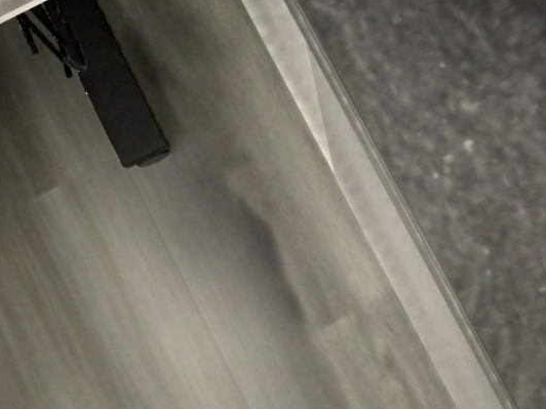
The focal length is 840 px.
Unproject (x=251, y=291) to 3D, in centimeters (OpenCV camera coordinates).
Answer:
(-2.9, 12.0, 115.1)

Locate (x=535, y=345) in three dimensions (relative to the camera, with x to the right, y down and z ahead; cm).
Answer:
(8.6, 4.6, 27.0)

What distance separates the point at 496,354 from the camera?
271mm

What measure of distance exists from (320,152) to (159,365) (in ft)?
1.208

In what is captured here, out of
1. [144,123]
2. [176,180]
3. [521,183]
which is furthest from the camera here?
[176,180]

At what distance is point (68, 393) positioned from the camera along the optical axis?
1166 millimetres

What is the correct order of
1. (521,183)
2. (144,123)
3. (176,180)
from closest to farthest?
1. (521,183)
2. (144,123)
3. (176,180)

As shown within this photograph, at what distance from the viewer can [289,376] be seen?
113.8cm

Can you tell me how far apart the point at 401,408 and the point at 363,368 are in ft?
0.242

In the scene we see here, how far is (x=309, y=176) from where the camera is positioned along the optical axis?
115.6 cm

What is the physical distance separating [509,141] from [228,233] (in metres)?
0.898

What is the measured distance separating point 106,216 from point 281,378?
1.088 feet

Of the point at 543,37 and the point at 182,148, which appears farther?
the point at 182,148

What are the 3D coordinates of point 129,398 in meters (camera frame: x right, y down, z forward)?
(-0.196, 0.266, 1.157)

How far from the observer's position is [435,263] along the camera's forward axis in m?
0.276

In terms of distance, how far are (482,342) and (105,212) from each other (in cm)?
95.8

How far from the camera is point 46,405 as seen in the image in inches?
45.96

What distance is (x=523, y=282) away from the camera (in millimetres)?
272

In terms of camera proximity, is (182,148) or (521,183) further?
(182,148)

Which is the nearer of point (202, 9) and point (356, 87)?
point (356, 87)

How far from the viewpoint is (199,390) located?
3.768ft

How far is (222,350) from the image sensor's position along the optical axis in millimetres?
1149

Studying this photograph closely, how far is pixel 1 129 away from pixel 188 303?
0.364 m
